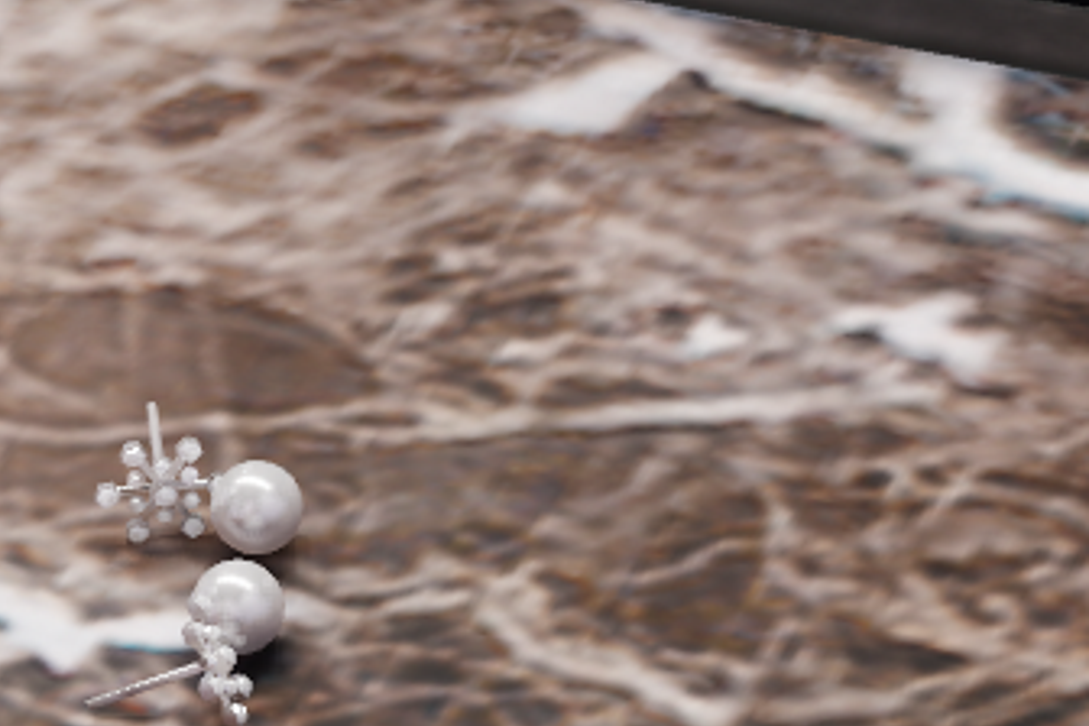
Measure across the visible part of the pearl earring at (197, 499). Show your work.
True size ≈ 1.4 cm
Opposite edges: (120, 460), (284, 544)
Apparent size = √((284 - 120)² + (544 - 460)²) = 184 px
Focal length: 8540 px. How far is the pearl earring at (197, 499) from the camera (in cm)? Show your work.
Depth = focal length · true size / apparent size = 8540 · 1.4 / 184 = 65.0 cm
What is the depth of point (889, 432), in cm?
65.9
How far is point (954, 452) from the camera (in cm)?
65.6
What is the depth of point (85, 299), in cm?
68.4
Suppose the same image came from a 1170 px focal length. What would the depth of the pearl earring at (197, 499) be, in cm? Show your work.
Depth = focal length · true size / apparent size = 1170 · 1.4 / 184 = 8.9 cm
